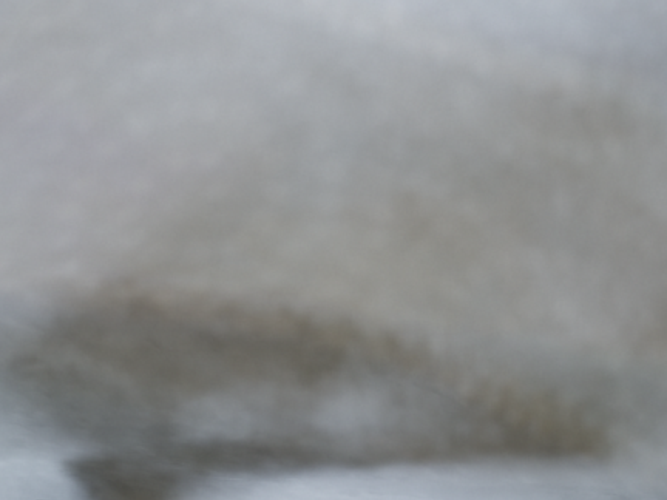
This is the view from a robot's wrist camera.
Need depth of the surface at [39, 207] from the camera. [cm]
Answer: It's 10 centimetres away.
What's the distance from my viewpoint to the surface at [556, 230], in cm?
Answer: I'd say 11 centimetres.
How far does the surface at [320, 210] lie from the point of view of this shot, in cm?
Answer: That's 11 centimetres.
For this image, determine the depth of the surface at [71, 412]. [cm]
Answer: About 11 centimetres from the camera.
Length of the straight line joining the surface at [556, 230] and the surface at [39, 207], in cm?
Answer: The distance is about 6 centimetres.
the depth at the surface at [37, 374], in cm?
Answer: Depth: 11 centimetres.
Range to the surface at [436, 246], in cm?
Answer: Roughly 11 centimetres.
